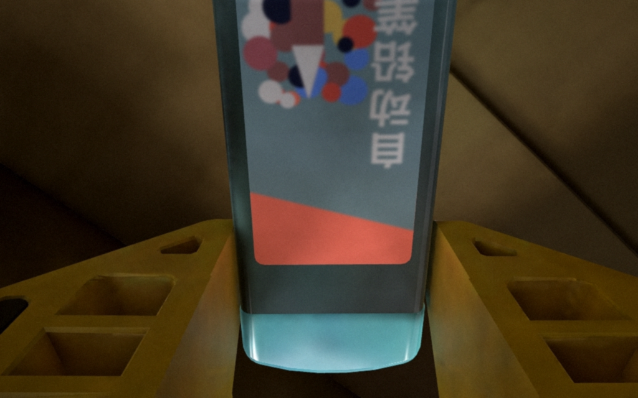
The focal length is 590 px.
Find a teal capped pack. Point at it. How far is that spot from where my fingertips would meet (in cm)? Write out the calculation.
Where the fingertips would meet: at (332, 242), depth ~ 9.8 cm
Teal capped pack: at (356, 125), depth ~ 8.0 cm
Forward = object depth - fingertip depth = 8.0 - 9.8 = -1.8 cm
Right of the fingertips ~ 0.3 cm
Down from the fingertips ~ -1.7 cm
Distance = sqrt(forward**2 + right**2 + down**2) = sqrt((-1.8)**2 + 0.3**2 + (-1.7)**2) = 2.5 cm
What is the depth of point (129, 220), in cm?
23.6
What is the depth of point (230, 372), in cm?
9.3
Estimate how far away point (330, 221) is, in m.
0.088
